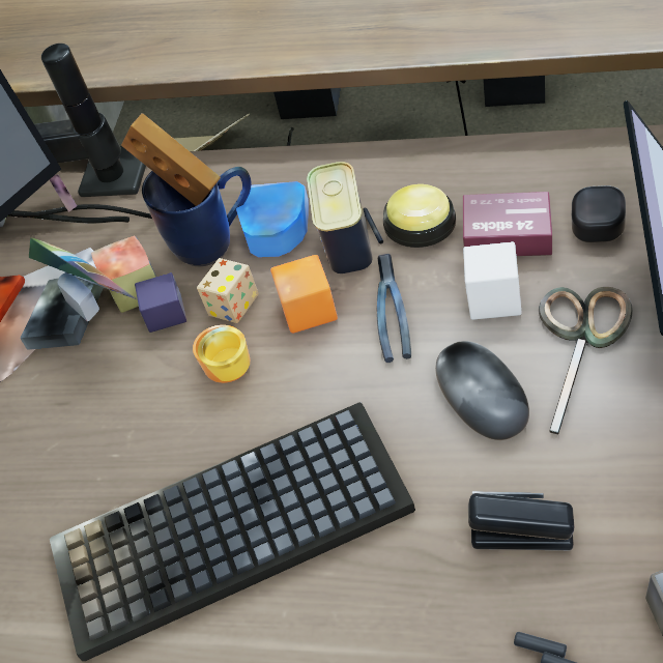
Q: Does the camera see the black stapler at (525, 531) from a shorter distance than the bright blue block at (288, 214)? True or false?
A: true
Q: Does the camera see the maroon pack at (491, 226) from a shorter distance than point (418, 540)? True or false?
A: false
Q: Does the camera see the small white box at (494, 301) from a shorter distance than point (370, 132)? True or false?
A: true
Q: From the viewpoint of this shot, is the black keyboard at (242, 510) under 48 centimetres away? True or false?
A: false
